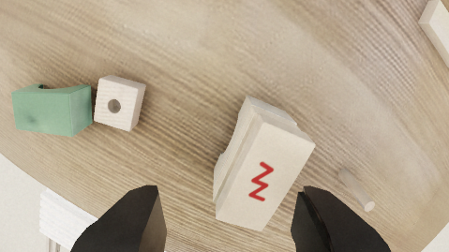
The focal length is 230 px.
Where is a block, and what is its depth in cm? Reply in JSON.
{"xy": [280, 153], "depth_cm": 10.7}
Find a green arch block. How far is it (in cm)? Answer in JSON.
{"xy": [43, 118], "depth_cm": 12.5}
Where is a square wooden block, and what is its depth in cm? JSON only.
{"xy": [123, 111], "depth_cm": 13.9}
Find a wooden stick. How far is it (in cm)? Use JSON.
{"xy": [366, 199], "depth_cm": 14.3}
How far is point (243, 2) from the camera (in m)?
0.13
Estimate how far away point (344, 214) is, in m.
0.07
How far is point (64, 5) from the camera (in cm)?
11.9
